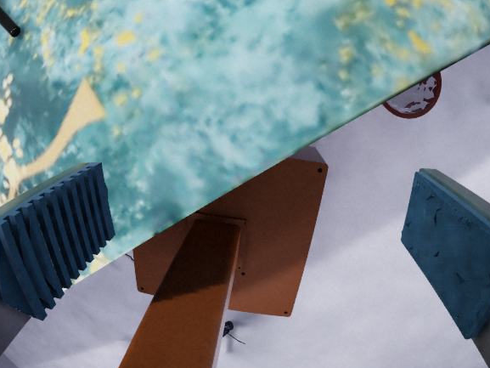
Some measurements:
Determine the left-right offset of the black pen barrel near (10,29) from the fingertips.
left by 7.3 inches
Along the approach direction, how far is the black pen barrel near (10,29) past the fingertips?
approx. 3.5 inches
What move in the plane at right angles to the fingers makes the tool tip face pixel (336,127) head-on?
right by 1.7 inches / up by 0.3 inches
How far should the end effector advance along its axis to be level with pixel (336,127)?
approx. 3.8 inches
How much higher or lower than the tool line is the black pen barrel near (10,29), as seen by the wrist camera?
up by 3.7 inches
What distance along the pointing axis separates the jaws from pixel (9,3)?
approx. 3.9 inches
Calculate the gripper-frame translation, excluding approach, that aligns the gripper with pixel (9,3).
left by 7.9 inches / up by 4.8 inches
